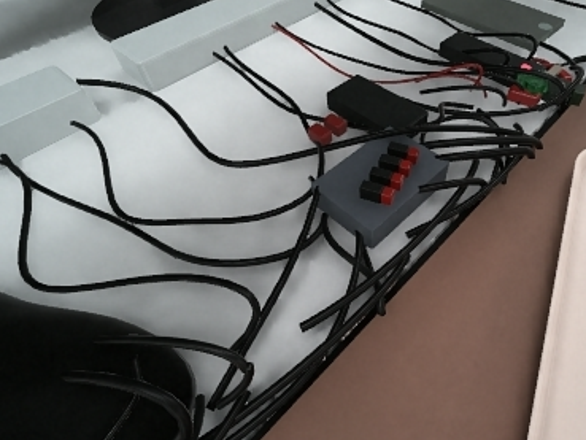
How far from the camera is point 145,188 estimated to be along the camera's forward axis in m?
0.34

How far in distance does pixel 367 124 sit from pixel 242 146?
11.3cm

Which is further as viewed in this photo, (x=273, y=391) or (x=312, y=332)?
(x=312, y=332)

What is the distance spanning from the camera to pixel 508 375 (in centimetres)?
20.2

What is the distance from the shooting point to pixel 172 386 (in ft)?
0.73

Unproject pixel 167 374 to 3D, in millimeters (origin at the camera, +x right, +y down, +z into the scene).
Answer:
(-63, 81, 226)

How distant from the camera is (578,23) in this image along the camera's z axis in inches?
16.36

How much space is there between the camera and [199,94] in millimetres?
416

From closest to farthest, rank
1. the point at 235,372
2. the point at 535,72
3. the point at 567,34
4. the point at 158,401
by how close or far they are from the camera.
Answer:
the point at 158,401 → the point at 235,372 → the point at 535,72 → the point at 567,34

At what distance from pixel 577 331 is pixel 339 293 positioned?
0.15m

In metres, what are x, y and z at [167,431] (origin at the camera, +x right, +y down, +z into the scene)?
(-0.060, 0.105, 0.216)

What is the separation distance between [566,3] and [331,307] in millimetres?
513

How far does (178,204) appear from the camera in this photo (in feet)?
1.07

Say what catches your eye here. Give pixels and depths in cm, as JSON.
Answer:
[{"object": "connector block", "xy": [380, 189], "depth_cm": 25.8}, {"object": "black cables", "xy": [323, 348], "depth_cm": 22.1}, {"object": "power adapter", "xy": [351, 94], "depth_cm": 35.5}]

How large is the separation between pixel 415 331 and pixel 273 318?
0.290 feet

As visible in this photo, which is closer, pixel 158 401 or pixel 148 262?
pixel 158 401

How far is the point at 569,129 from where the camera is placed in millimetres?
305

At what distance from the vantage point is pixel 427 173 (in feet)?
0.90
